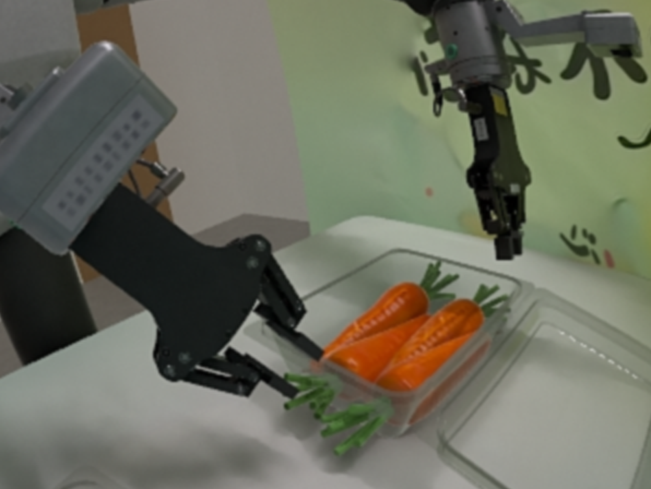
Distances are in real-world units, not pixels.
Q1. How far is the spot at pixel <59, 285> to the spot at pixel <107, 190>?
A1. Approx. 47.2 cm

Q2. Say which is more distant from the camera: the spot at pixel <391, 310> or the spot at pixel <65, 159>.
A2. The spot at pixel <391, 310>

Q3. Check: the spot at pixel <137, 264> nearer than 30 cm to camera? Reply YES or NO.
A3. YES

Q4. Work out how far the spot at pixel <4, 76> is from the camera's viewpoint.
A4. Approx. 33.1 cm

